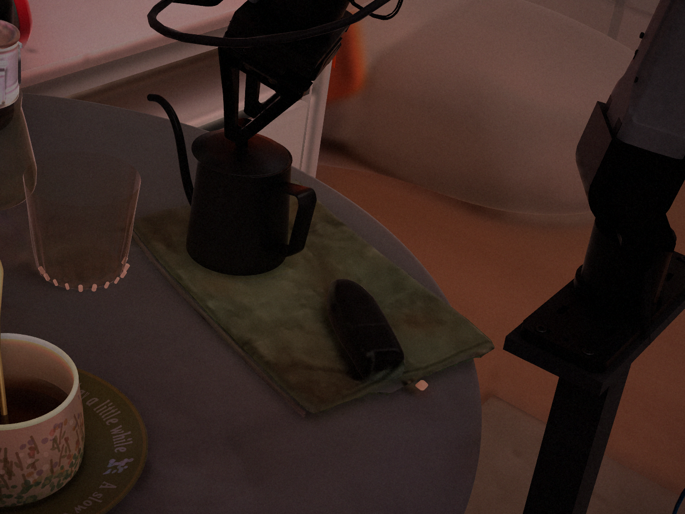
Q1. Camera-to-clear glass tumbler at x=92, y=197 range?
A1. 94.3 centimetres

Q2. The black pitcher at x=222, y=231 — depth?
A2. 91.7 centimetres

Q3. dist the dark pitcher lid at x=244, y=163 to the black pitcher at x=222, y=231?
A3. 5.5 centimetres

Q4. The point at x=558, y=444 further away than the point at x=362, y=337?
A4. Yes

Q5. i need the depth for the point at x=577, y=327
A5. 90.6 centimetres

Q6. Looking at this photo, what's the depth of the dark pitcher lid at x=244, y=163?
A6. 90.2 centimetres

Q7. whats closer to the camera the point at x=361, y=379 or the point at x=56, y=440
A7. The point at x=56, y=440

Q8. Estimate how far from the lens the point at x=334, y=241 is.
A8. 99.8 centimetres

